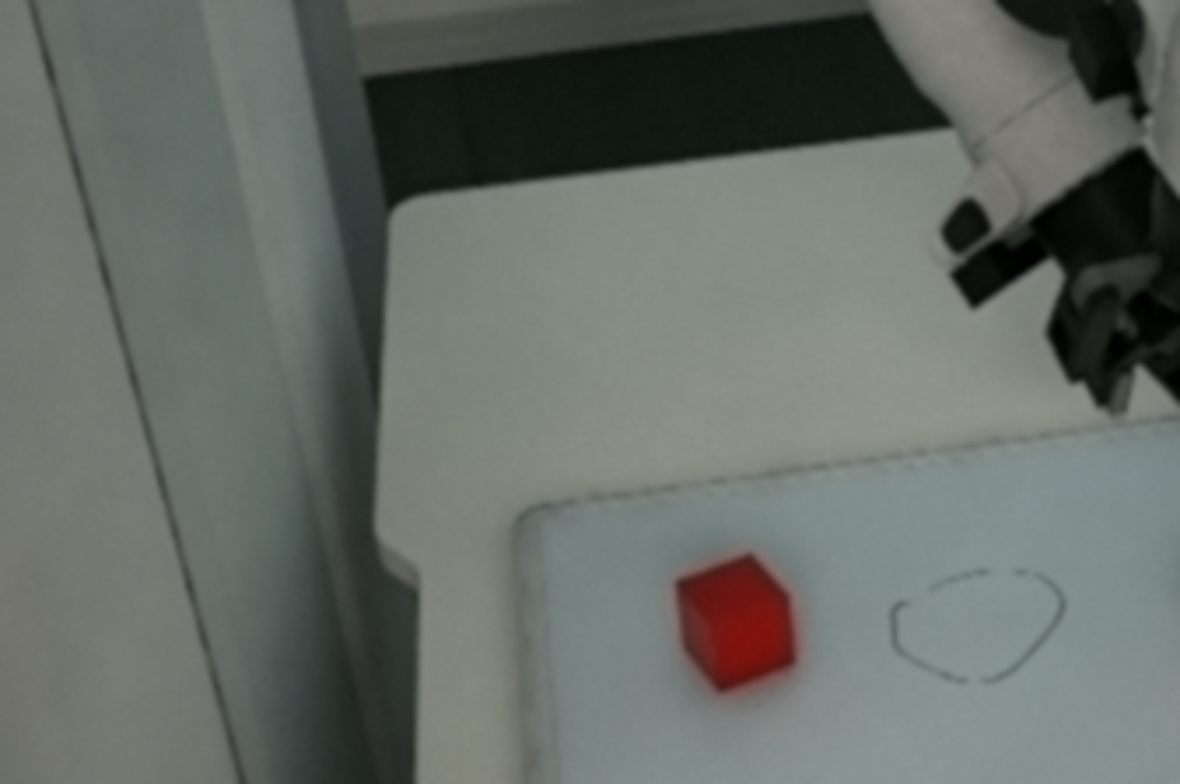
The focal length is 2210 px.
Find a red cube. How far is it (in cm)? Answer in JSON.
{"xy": [730, 642], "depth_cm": 122.5}
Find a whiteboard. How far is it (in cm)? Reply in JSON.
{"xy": [971, 736], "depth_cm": 119.5}
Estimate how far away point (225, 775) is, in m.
1.10
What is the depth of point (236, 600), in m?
1.19
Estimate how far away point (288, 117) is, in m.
1.64
